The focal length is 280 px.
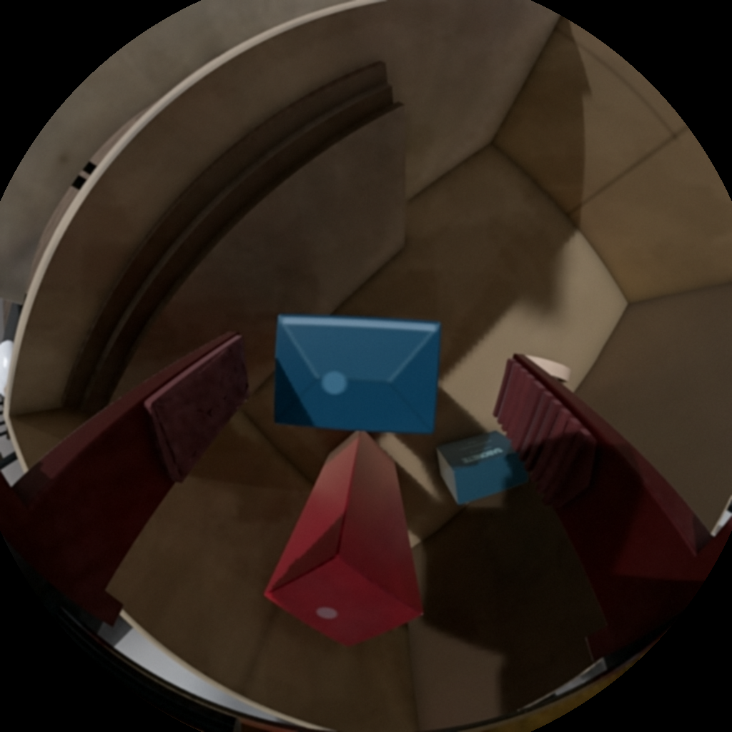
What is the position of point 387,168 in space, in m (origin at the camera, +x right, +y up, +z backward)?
(0.013, 0.122, -0.140)

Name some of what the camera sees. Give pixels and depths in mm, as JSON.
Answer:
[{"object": "blue box", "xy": [347, 382], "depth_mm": 91}, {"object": "red box", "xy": [347, 593], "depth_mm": 82}]

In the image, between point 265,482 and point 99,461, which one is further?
point 265,482

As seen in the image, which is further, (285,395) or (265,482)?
(265,482)

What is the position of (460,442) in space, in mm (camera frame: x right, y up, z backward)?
(97, -79, -267)

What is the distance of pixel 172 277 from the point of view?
9.9 centimetres

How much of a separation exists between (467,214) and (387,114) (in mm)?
202

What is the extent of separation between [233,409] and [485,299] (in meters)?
0.268

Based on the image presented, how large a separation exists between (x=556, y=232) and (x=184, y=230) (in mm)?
377

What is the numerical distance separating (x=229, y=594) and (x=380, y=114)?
0.261 meters

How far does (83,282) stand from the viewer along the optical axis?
0.211 feet

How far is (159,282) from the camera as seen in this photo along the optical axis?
95 mm

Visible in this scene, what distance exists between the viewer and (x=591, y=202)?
0.210 metres

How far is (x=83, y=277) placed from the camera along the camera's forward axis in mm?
63

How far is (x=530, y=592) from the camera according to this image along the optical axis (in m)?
0.124

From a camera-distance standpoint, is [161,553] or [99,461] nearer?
[99,461]

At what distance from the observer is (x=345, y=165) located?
0.383ft

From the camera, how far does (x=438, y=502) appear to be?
10.84 inches
